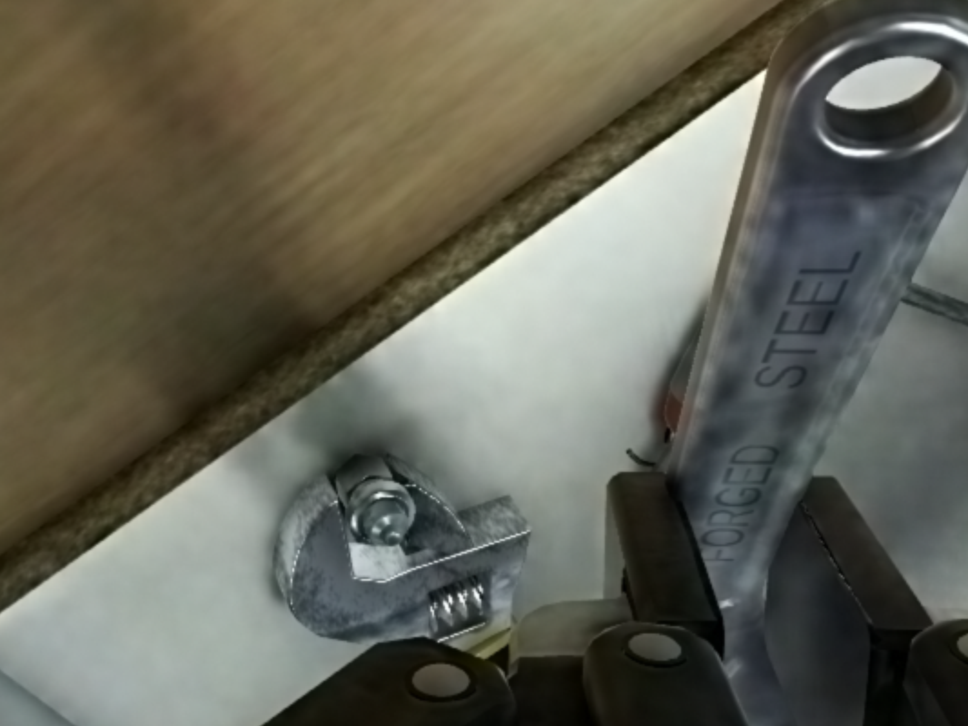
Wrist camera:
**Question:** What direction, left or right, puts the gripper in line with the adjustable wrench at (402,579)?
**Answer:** Left

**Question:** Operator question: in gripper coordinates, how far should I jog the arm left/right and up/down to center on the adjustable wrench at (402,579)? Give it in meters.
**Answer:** Left by 0.040 m; down by 0.076 m

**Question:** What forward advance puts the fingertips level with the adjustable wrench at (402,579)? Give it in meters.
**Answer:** 0.138 m

